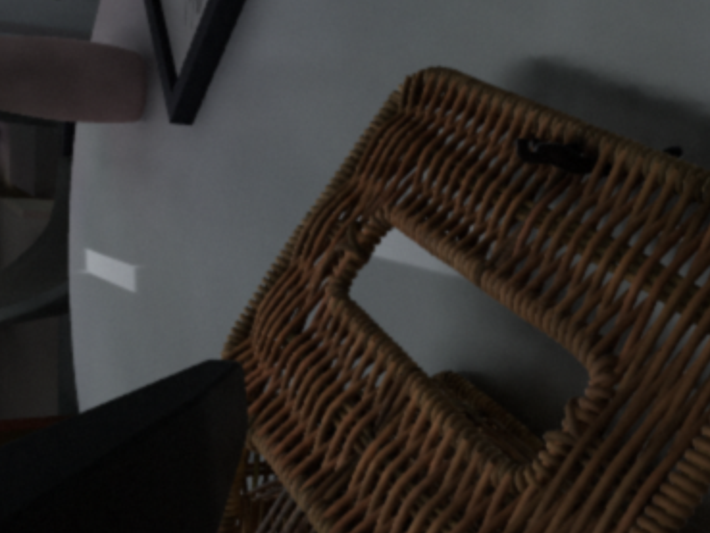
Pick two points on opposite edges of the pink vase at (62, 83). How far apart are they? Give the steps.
True size ≈ 6.0 cm
Edge pixels: (59, 120), (66, 38)
Apparent size = √((66 − 59)² + (120 − 38)²) = 82 px
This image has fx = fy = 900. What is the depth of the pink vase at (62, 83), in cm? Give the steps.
Depth = focal length × true size / apparent size = 900 × 6.0 / 82 = 65.9 cm
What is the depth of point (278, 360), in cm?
29.2
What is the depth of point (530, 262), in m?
0.233
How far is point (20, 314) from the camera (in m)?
1.331
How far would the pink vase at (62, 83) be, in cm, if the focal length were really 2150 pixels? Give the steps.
Depth = focal length × true size / apparent size = 2150 × 6.0 / 82 = 157.3 cm
